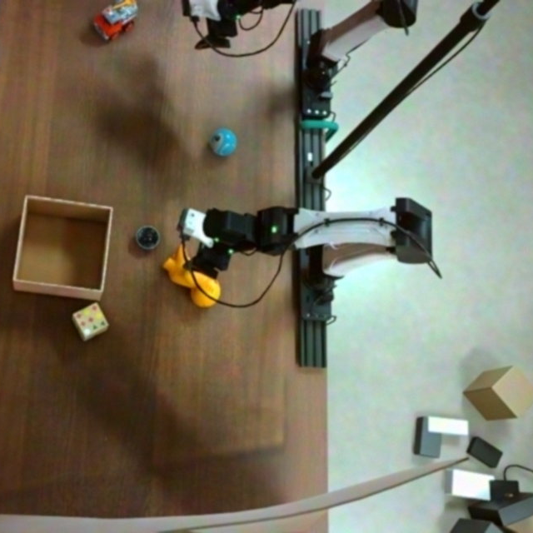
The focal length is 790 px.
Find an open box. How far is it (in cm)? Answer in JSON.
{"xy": [77, 263], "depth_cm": 174.1}
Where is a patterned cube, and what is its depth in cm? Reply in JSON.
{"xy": [92, 325], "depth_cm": 166.0}
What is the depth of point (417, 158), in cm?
277.0
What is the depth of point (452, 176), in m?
2.774
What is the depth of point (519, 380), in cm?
243.1
